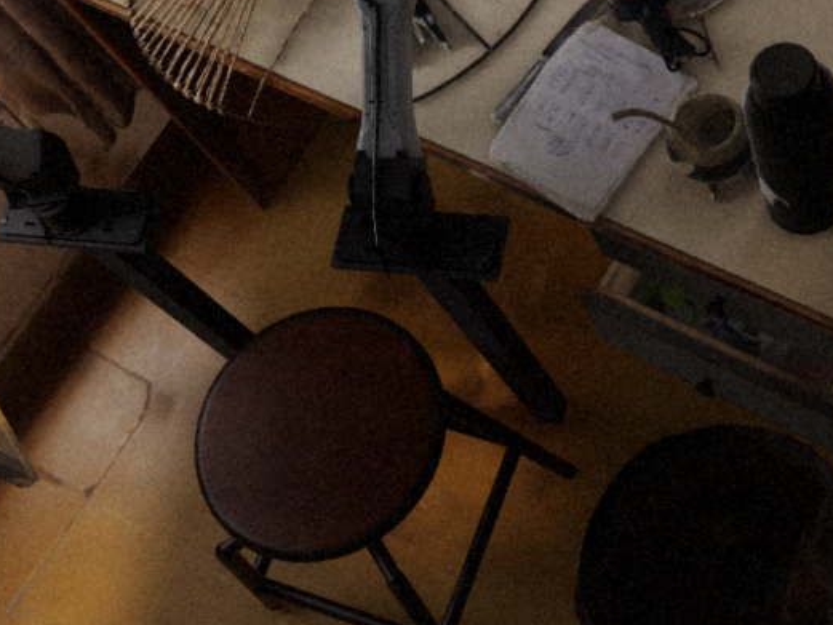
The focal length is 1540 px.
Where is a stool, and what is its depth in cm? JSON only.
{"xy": [285, 456], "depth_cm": 206.9}
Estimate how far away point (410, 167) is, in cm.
172.5
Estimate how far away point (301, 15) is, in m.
2.02
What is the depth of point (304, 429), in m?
2.08
